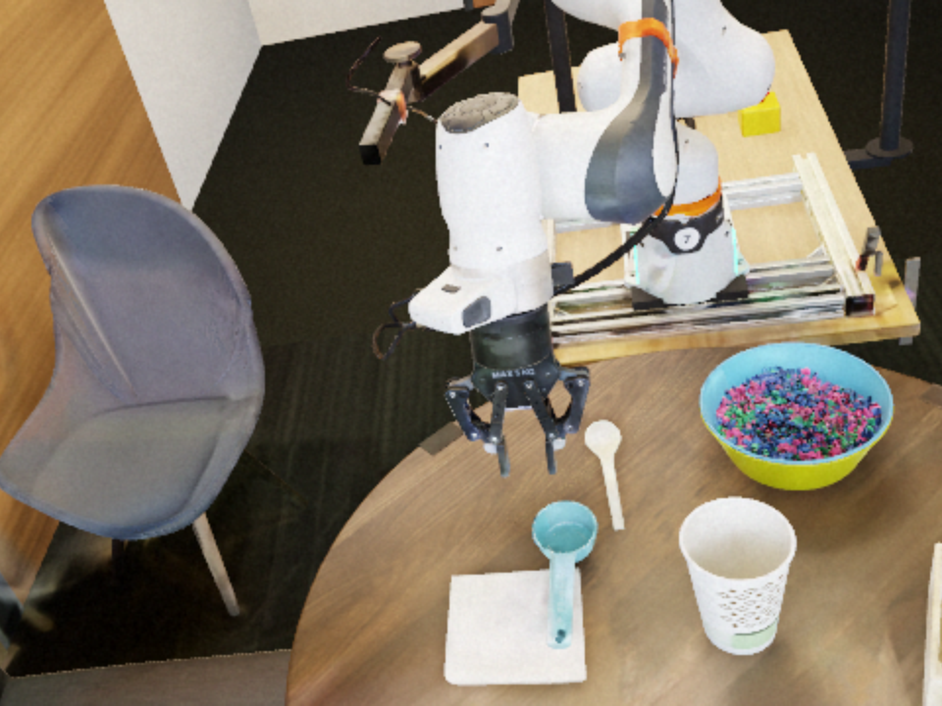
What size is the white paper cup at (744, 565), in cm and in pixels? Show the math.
True size ≈ 12.8 cm
Edge pixels: (725, 498), (768, 645)
Size in pixels = sqrt((768 - 725)^2 + (645 - 498)^2) = 153 px
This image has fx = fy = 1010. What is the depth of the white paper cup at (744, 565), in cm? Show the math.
Distance from the camera = focal length * true size / size in pixels = 1010 * 12.8 / 153 = 84.5 cm
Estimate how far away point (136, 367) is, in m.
2.485
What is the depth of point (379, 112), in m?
1.103
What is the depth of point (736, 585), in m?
0.782
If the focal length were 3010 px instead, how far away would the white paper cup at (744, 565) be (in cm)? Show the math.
Distance from the camera = focal length * true size / size in pixels = 3010 * 12.8 / 153 = 251.8 cm
